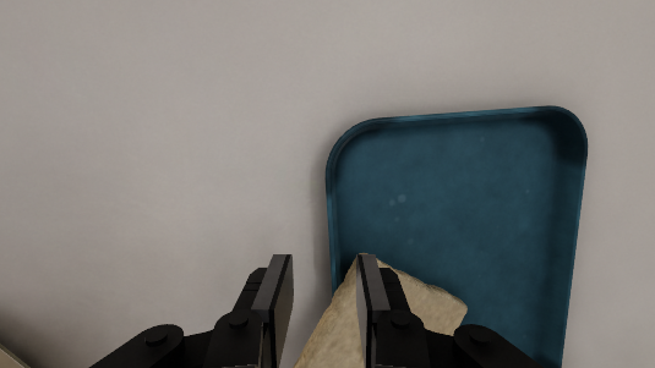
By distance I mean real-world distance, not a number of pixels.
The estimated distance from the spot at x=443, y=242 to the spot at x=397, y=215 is 40 mm.
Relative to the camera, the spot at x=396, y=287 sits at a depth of 120 mm.
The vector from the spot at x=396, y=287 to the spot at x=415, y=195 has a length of 120 mm.
